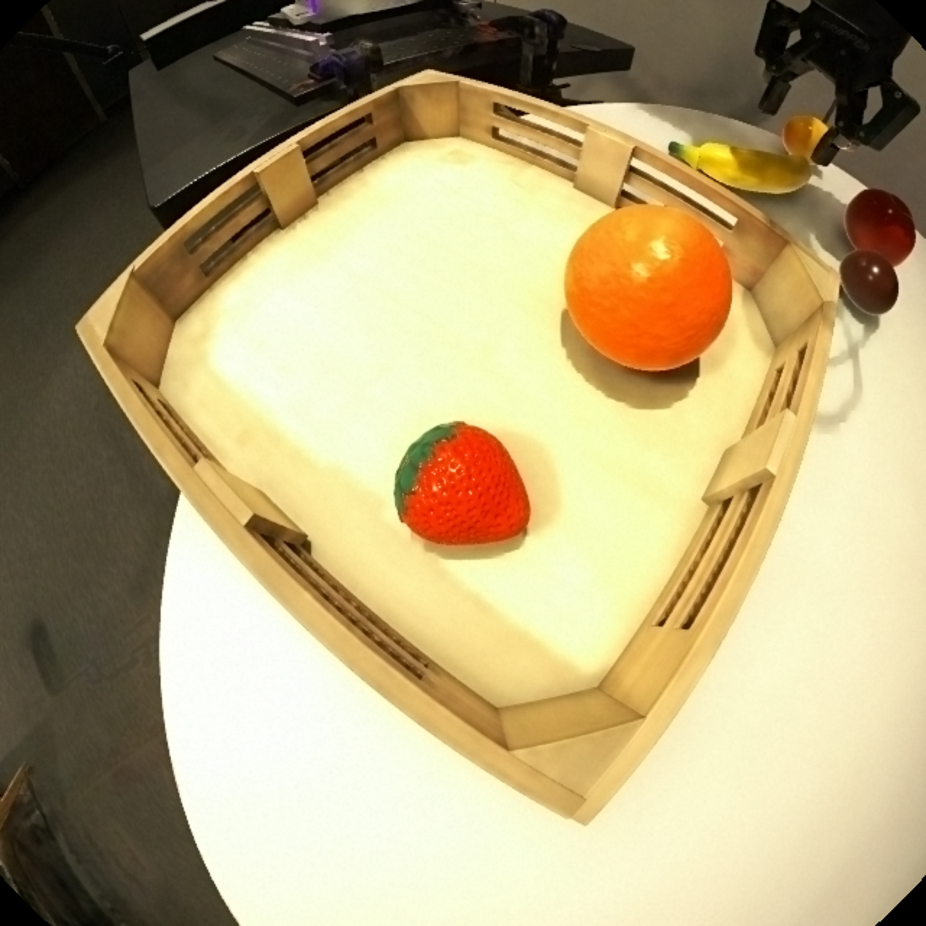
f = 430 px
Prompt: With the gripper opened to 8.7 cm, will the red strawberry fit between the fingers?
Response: yes

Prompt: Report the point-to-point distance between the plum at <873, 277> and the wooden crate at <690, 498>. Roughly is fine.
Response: 24 cm

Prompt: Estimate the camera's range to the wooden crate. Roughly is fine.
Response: 17 cm

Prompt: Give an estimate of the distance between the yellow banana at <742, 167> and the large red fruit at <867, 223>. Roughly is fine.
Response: 14 cm

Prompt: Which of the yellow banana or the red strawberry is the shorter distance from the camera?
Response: the red strawberry

